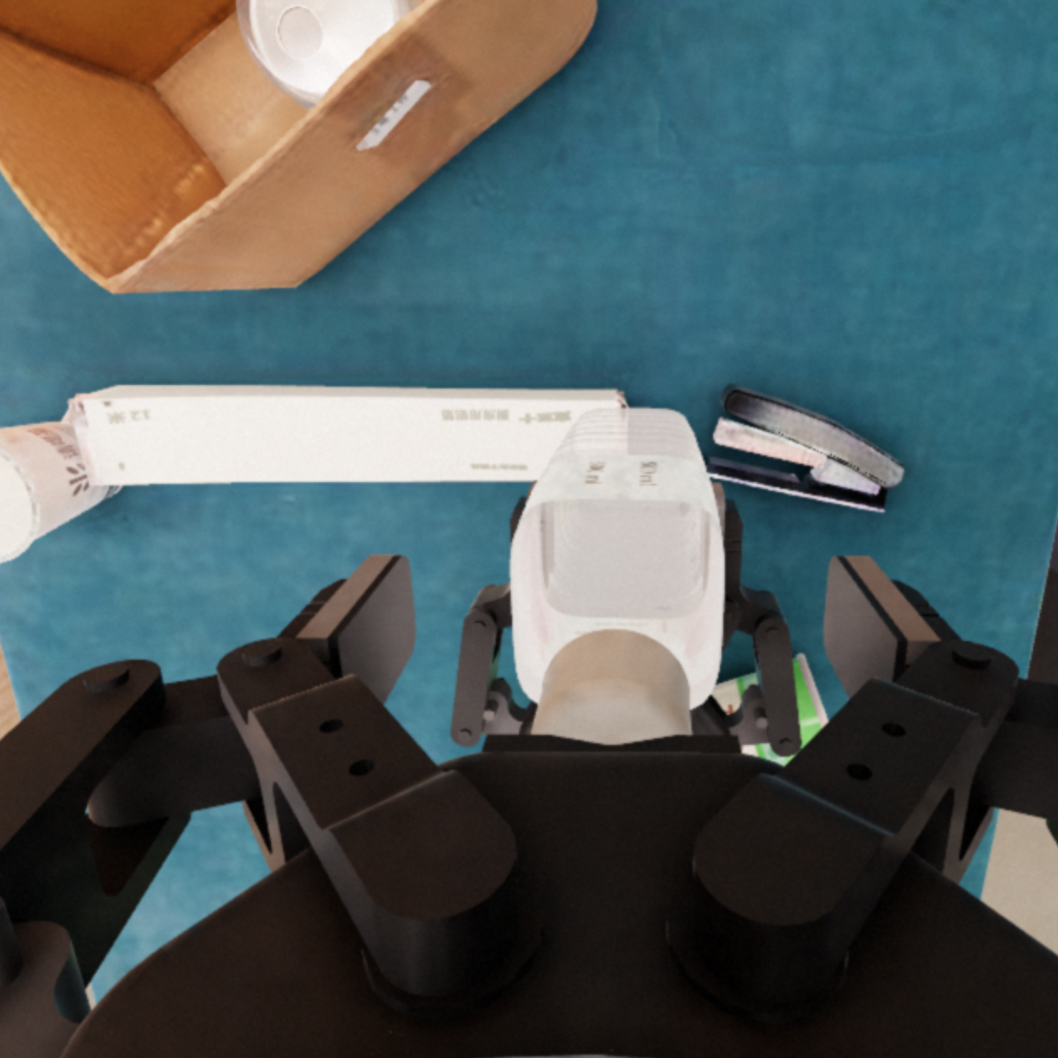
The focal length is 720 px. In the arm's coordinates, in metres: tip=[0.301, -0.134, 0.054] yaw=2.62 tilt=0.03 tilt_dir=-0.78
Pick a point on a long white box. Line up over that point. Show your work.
Long white box: pixel (210, 436)
Going straight down, the gripper lands at: (622, 547)
Gap right in the image ≈ -0.241 m
Gap up in the image ≈ -0.021 m, ignoring height (the point only appears above the landing spot because of the viewpoint)
Image right, in the arm's axes = (cos(yaw), sin(yaw)) = (cos(2.62), sin(2.62)) = (-0.867, 0.498)
Image up, in the arm's axes = (-sin(yaw), cos(yaw)) = (-0.498, -0.867)
Move = gap right · image right + gap up · image up = -0.241 · (-0.867, 0.498) + (-0.021) · (-0.498, -0.867) = (0.219, -0.102) m
New position = tip + move = (0.301, -0.134) + (0.219, -0.102) = (0.520, -0.236) m
Length of the move = √(0.219² + (-0.102)²) = 0.242 m
Already lined up (within 0.02 m)? 0.242 ≥ 0.02, so no
